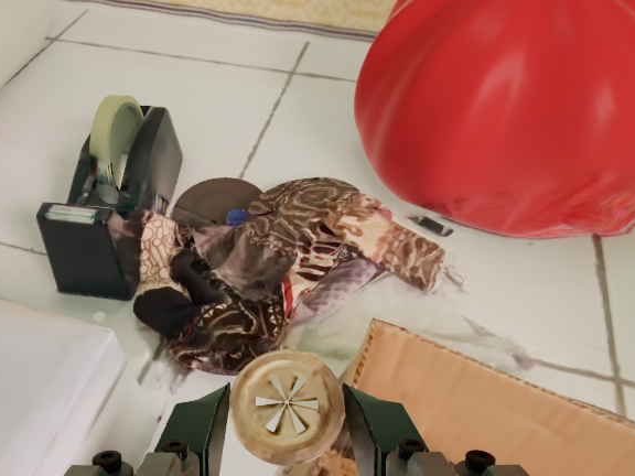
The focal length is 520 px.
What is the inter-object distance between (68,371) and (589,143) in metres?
0.34

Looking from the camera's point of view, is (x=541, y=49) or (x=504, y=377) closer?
(x=504, y=377)

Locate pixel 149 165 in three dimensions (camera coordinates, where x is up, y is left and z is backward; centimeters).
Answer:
(5.6, 13.1, -39.7)

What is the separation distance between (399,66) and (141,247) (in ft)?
0.78

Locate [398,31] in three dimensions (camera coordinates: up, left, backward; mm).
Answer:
(159, -62, -407)

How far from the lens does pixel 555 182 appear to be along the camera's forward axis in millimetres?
375

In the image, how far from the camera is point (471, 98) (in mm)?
357

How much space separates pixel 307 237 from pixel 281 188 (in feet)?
0.24

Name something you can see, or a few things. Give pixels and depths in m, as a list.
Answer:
- slotted disc (294, 451): 0.159 m
- black tape dispenser (100, 238): 0.342 m

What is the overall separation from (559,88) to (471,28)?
2.75 inches

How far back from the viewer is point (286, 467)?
0.680ft

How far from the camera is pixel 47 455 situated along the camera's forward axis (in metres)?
0.20

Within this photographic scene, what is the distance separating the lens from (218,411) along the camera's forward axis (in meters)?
0.14

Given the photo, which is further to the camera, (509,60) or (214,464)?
(509,60)

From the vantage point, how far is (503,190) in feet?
1.29

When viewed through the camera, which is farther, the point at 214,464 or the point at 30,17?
the point at 30,17

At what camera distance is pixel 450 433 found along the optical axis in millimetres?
275

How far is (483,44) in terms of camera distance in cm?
35.5
